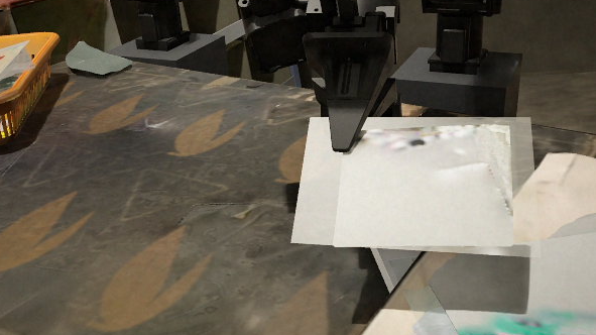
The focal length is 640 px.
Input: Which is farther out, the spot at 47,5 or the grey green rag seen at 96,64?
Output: the spot at 47,5
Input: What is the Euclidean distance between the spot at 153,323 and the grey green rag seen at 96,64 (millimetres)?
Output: ~562 mm
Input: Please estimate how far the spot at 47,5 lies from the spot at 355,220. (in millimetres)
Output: ~1046 mm
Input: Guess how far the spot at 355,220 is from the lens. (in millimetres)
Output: ~383 mm
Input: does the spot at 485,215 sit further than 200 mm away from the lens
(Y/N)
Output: Y
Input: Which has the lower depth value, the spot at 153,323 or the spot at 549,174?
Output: the spot at 153,323
